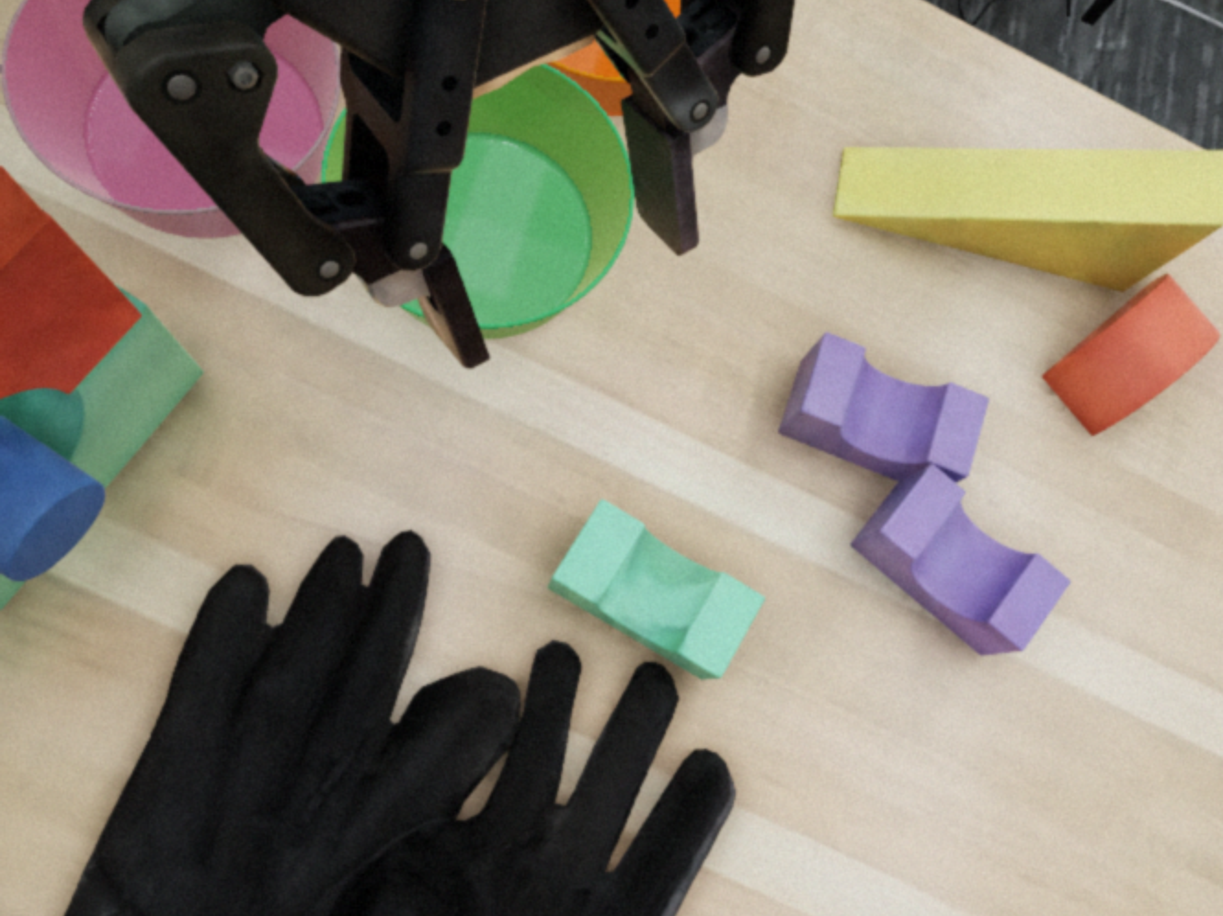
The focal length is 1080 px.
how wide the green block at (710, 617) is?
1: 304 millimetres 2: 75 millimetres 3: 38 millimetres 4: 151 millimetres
3
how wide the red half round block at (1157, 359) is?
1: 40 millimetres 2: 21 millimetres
1
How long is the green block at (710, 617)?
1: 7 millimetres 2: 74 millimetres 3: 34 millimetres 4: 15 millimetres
2
